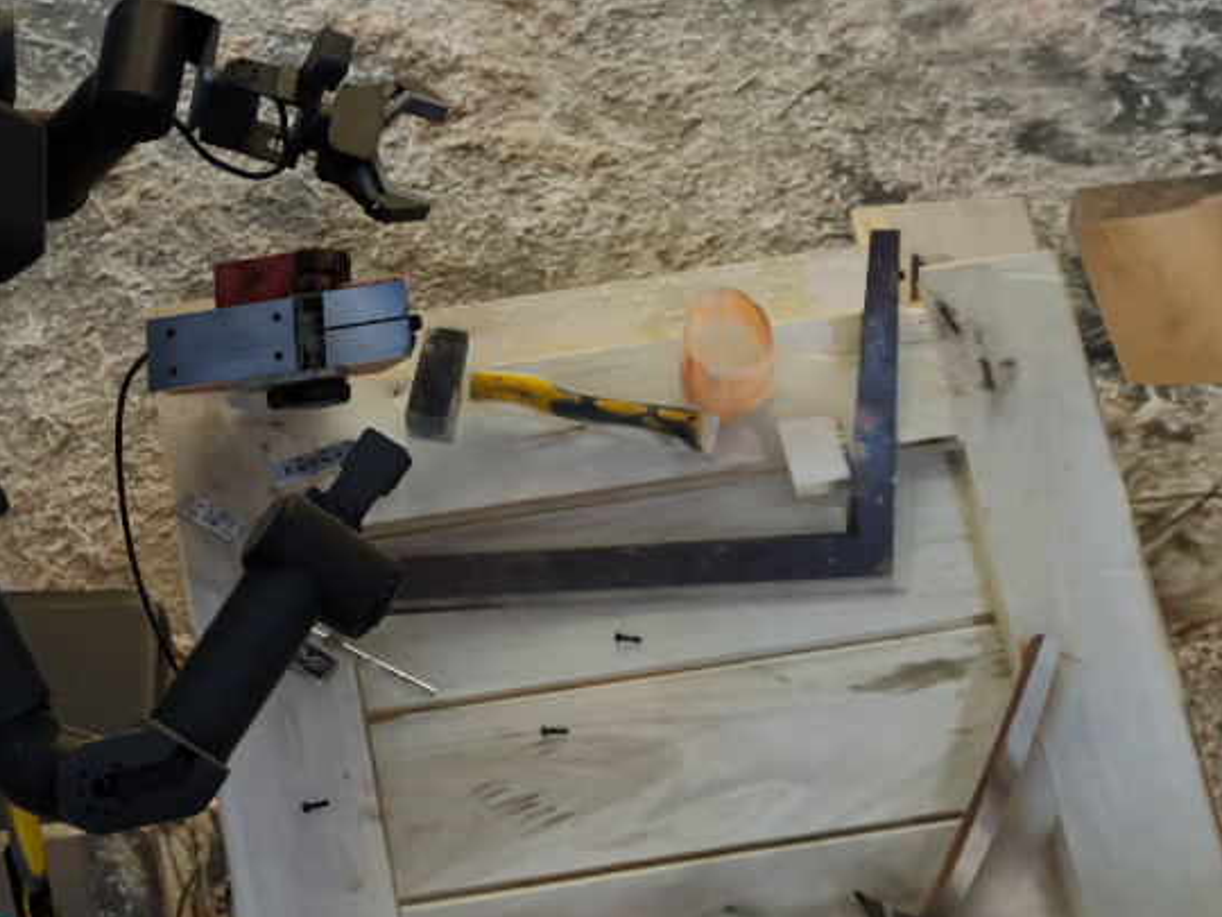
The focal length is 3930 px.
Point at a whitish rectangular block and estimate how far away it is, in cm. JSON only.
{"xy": [829, 456], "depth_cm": 370.4}
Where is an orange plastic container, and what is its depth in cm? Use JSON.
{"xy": [727, 345], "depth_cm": 378.0}
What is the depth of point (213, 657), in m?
3.238
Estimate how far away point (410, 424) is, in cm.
370.4
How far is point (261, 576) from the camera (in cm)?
325.7
